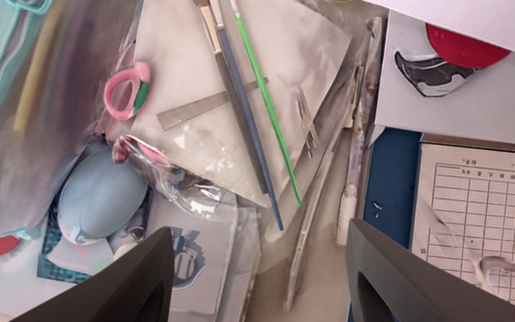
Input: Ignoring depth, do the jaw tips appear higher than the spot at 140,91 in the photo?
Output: no
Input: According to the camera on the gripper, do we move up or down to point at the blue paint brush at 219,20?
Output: up
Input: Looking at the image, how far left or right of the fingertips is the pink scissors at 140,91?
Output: left by 0.07 metres
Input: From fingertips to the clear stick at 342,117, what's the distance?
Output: approximately 0.20 metres
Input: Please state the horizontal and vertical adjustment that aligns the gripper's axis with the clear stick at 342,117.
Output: right by 0.06 metres; down by 0.04 metres
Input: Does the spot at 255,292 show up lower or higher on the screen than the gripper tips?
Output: lower
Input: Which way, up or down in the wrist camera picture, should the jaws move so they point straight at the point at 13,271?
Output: down
